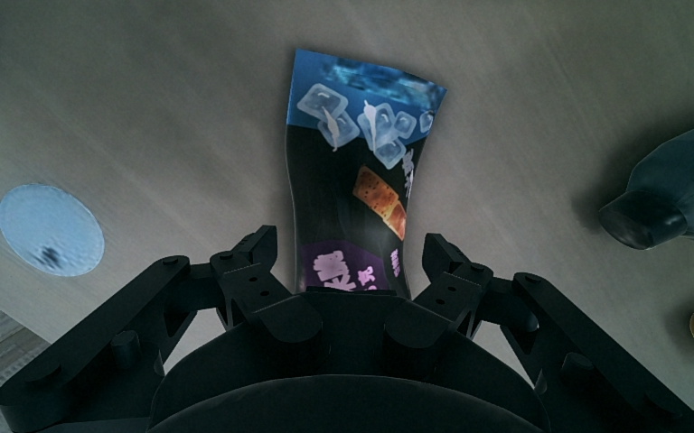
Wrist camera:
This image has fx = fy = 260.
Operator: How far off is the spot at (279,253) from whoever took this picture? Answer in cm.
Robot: Approximately 20.0 cm.
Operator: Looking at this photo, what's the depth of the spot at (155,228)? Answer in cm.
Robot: The camera is 19.5 cm from the spot at (155,228).
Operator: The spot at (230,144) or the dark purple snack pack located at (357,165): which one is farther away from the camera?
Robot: It would be the spot at (230,144).
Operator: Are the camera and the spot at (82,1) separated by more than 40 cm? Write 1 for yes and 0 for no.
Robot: 0
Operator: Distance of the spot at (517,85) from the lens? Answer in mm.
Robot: The depth is 163 mm.
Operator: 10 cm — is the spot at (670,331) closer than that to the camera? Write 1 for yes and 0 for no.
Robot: 0
